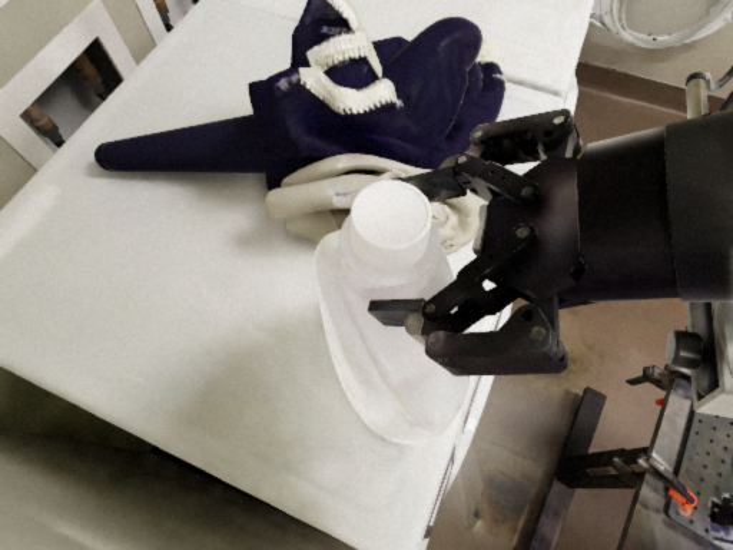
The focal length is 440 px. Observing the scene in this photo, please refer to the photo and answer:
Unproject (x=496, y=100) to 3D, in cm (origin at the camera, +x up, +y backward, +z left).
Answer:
(25.4, -64.1, -18.9)

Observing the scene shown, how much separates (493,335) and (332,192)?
0.324 m

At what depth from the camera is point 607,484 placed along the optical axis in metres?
1.139

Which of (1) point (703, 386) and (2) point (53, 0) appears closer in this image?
(1) point (703, 386)

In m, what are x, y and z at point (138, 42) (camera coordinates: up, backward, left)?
(0.447, -0.843, 0.439)

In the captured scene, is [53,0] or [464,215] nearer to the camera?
[464,215]

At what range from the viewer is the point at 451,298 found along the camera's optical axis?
0.216 meters

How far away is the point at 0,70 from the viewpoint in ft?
2.066

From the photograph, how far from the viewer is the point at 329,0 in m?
0.482

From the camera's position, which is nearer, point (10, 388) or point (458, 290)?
point (458, 290)

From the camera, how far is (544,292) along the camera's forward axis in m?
0.196

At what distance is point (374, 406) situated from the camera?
0.375m

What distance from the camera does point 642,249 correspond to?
168 mm

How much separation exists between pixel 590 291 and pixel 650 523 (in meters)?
0.821

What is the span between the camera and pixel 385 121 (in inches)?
20.45

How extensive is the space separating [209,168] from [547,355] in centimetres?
53.1

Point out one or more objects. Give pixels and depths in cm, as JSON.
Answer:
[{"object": "navy garment", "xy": [413, 103], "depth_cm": 52.6}]

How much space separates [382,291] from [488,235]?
0.071m
